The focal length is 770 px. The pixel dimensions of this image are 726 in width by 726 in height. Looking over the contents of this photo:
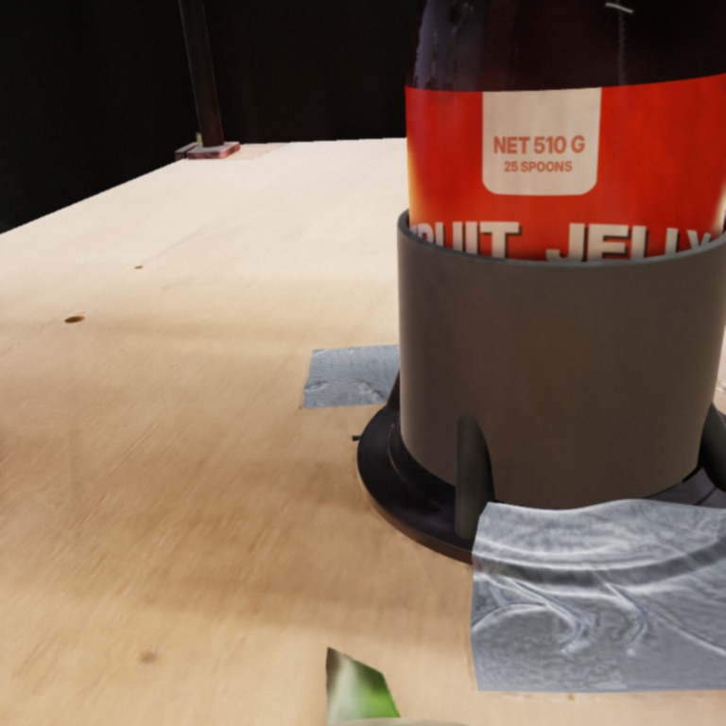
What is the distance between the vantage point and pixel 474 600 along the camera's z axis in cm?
16.2

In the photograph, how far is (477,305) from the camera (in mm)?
162

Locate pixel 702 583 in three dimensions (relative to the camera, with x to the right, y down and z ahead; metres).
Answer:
(0.071, 0.046, 0.161)

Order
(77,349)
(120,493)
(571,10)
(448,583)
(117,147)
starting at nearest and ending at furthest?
(571,10) → (448,583) → (120,493) → (77,349) → (117,147)

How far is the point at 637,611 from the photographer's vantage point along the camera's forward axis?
15.4 cm

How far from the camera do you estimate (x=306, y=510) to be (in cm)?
19.6

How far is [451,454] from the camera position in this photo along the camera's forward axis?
0.182 m

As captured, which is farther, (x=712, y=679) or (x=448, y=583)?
(x=448, y=583)

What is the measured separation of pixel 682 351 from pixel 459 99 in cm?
7.0

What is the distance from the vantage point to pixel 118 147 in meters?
0.882

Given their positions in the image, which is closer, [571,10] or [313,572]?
[571,10]

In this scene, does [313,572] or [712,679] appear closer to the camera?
[712,679]

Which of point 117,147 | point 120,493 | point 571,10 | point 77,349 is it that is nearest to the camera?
point 571,10

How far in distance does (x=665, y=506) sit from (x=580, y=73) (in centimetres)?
9.5

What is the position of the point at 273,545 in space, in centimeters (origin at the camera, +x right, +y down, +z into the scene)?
(-2.1, 4.4, 18.4)

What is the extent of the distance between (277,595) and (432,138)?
0.103m

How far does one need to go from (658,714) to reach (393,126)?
29.81 inches

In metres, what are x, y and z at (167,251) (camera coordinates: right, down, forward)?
(-0.112, -0.064, 0.442)

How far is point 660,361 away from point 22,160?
2.896ft

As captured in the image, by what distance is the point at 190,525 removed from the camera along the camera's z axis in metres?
0.194

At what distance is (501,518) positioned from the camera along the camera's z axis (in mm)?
172

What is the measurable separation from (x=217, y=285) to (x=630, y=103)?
265mm

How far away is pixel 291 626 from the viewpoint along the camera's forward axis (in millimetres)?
159
